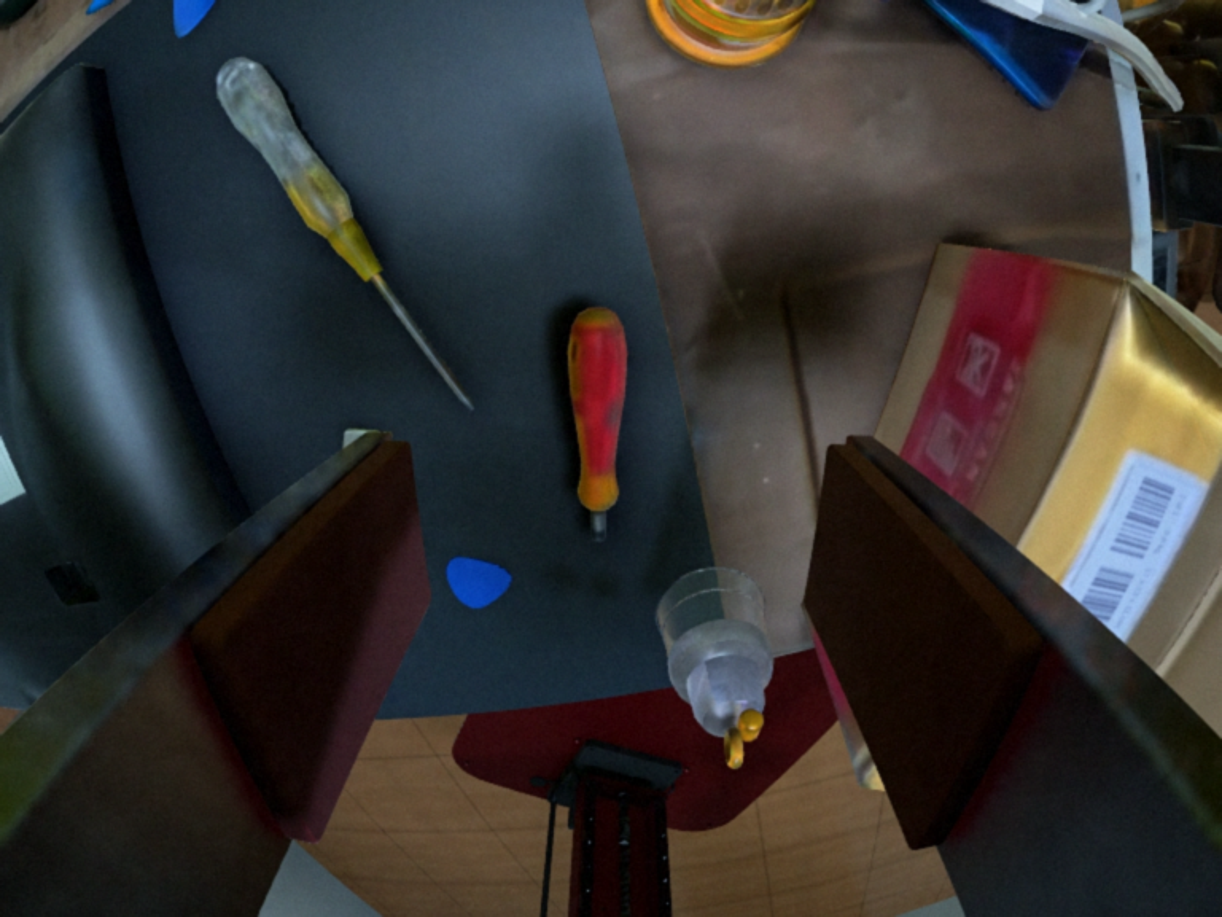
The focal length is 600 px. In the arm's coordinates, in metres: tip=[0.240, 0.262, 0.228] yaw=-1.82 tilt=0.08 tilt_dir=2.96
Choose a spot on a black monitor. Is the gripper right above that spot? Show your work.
Black monitor: at (174, 366)
Where the gripper would land: (617, 308)
Gap right in the picture ~ -0.196 m
Gap up in the picture ~ -0.013 m
Picture right, in the arm's axes = (cos(yaw), sin(yaw)) = (cos(-1.82), sin(-1.82)) = (-0.247, -0.969)
Picture up, in the arm's axes = (-sin(yaw), cos(yaw)) = (0.969, -0.247)
Move = gap right * picture right + gap up * picture up = -0.196 * (-0.247, -0.969) + (-0.013) * (0.969, -0.247) = (0.036, 0.193) m
Goal = tip + move = (0.240, 0.262) + (0.036, 0.193) = (0.276, 0.455) m
Distance to move = sqrt(0.036**2 + 0.193**2) = 0.196 m
Lined up (within 0.02 m)? 0.196 >= 0.02, so no
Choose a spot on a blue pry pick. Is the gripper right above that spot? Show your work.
Blue pry pick: at (484, 583)
Where the gripper would land: (617, 308)
Gap right in the picture ~ -0.060 m
Gap up in the picture ~ -0.122 m
Picture right, in the arm's axes = (cos(yaw), sin(yaw)) = (cos(-1.82), sin(-1.82)) = (-0.247, -0.969)
Picture up, in the arm's axes = (-sin(yaw), cos(yaw)) = (0.969, -0.247)
Move = gap right * picture right + gap up * picture up = -0.060 * (-0.247, -0.969) + (-0.122) * (0.969, -0.247) = (-0.103, 0.088) m
Goal = tip + move = (0.240, 0.262) + (-0.103, 0.088) = (0.137, 0.350) m
Distance to move = sqrt((-0.103)**2 + 0.088**2) = 0.135 m
Lined up (within 0.02 m)? 0.135 >= 0.02, so no
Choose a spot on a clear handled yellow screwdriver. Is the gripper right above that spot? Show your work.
Clear handled yellow screwdriver: at (272, 118)
Where the gripper would land: (617, 308)
Gap right in the picture ~ -0.124 m
Gap up in the picture ~ 0.081 m
Picture right, in the arm's axes = (cos(yaw), sin(yaw)) = (cos(-1.82), sin(-1.82)) = (-0.247, -0.969)
Picture up, in the arm's axes = (-sin(yaw), cos(yaw)) = (0.969, -0.247)
Move = gap right * picture right + gap up * picture up = -0.124 * (-0.247, -0.969) + 0.081 * (0.969, -0.247) = (0.109, 0.100) m
Goal = tip + move = (0.240, 0.262) + (0.109, 0.100) = (0.349, 0.362) m
Distance to move = sqrt(0.109**2 + 0.100**2) = 0.148 m
Lined up (within 0.02 m)? 0.148 >= 0.02, so no
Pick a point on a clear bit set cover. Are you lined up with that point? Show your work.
Clear bit set cover: at (726, 645)
Where the gripper would land: (617, 308)
Gap right in the picture ~ 0.044 m
Gap up in the picture ~ -0.119 m
Picture right, in the arm's axes = (cos(yaw), sin(yaw)) = (cos(-1.82), sin(-1.82)) = (-0.247, -0.969)
Picture up, in the arm's axes = (-sin(yaw), cos(yaw)) = (0.969, -0.247)
Move = gap right * picture right + gap up * picture up = 0.044 * (-0.247, -0.969) + (-0.119) * (0.969, -0.247) = (-0.126, -0.013) m
Goal = tip + move = (0.240, 0.262) + (-0.126, -0.013) = (0.114, 0.249) m
Distance to move = sqrt((-0.126)**2 + (-0.013)**2) = 0.127 m
Lined up (within 0.02 m)? 0.127 >= 0.02, so no
